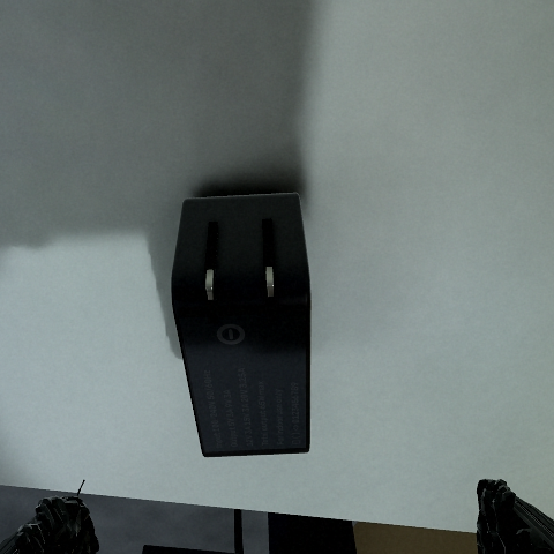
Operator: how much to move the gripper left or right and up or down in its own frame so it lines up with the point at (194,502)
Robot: 32 mm left; 115 mm down
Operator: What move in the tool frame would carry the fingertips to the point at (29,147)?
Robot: 60 mm left; 46 mm up; 72 mm forward
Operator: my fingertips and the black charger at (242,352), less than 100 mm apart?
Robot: yes
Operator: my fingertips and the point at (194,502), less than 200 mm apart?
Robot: yes
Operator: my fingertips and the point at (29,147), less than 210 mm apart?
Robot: yes
